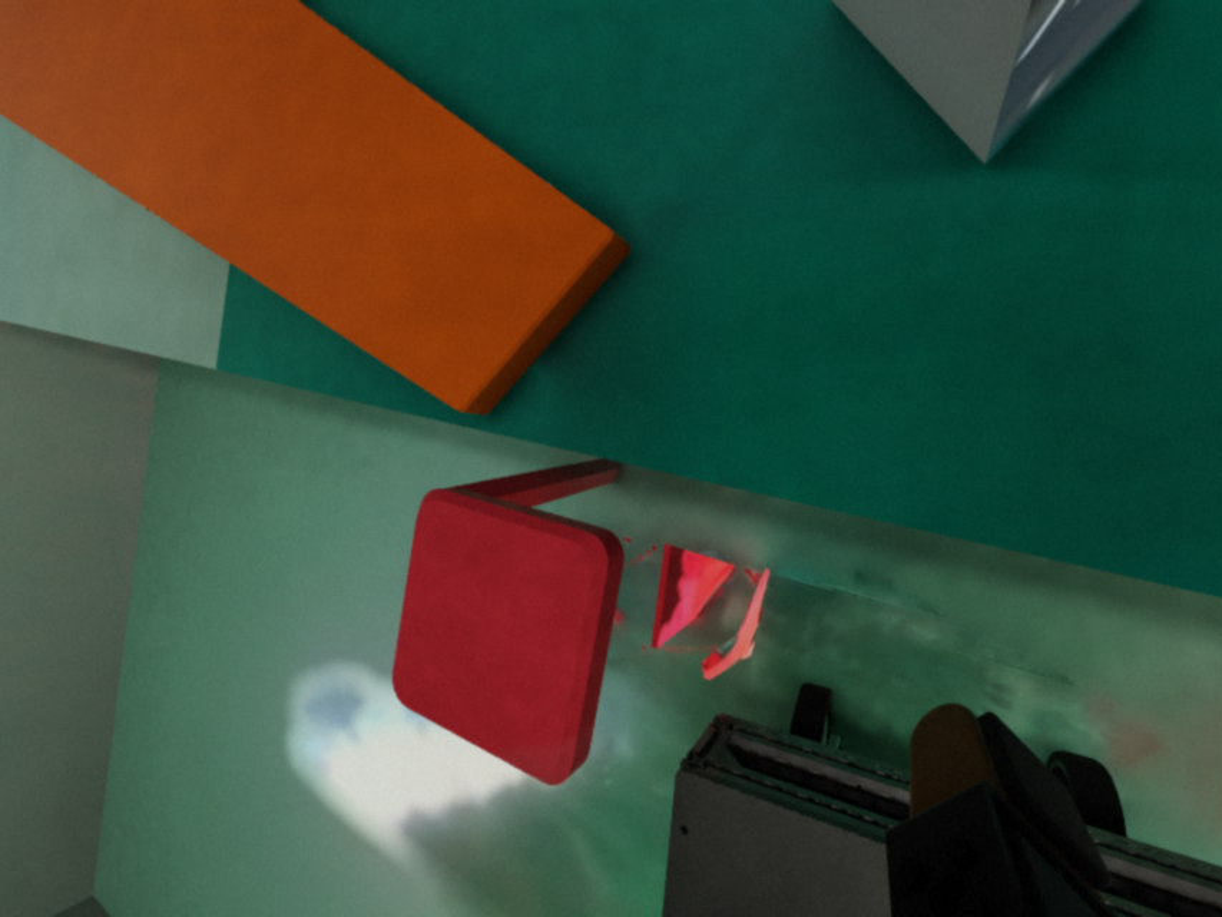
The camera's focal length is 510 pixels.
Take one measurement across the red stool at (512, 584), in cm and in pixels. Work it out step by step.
Actual size ≈ 34.2 cm
Opposite edges: (487, 752), (530, 471)
Apparent size = √((530 - 487)² + (752 - 471)²) = 284 px
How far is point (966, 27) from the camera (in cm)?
10.8
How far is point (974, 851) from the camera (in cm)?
7.2
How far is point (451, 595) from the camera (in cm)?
54.7
